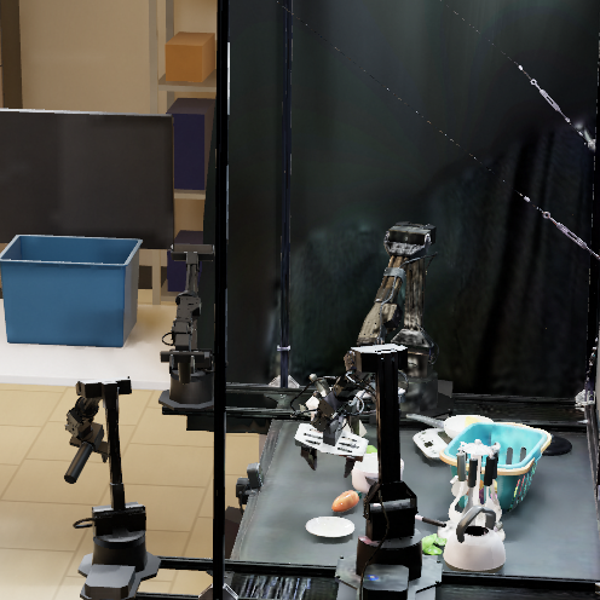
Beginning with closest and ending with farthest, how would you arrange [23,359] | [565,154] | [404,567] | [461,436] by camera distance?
1. [404,567]
2. [461,436]
3. [565,154]
4. [23,359]

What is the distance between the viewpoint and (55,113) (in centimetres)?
542.8

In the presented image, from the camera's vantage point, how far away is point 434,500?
424.2 cm

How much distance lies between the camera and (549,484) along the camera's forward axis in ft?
14.215

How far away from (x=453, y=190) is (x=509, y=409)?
0.551 m

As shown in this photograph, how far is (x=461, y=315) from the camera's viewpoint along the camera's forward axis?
4806 mm

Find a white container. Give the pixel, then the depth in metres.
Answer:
(467, 555), 3.876 metres

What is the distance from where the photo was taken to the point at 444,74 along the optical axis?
462.0 cm

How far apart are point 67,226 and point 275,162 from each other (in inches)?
39.11

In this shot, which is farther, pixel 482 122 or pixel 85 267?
pixel 85 267

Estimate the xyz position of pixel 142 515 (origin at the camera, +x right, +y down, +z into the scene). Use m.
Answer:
(-0.306, 0.418, 3.822)

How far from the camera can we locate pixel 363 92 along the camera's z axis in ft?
15.238

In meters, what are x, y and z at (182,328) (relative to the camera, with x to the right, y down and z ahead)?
(-0.268, 0.065, 4.503)

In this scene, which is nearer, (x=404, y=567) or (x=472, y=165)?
(x=404, y=567)

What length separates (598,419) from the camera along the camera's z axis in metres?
4.731

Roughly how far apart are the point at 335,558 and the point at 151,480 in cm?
240.2

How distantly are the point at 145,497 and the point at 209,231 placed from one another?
152.6 centimetres

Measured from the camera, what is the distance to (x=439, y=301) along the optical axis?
483.0 cm

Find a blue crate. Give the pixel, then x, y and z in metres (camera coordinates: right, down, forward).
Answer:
(62, 296), at (-0.630, -0.008, 5.256)
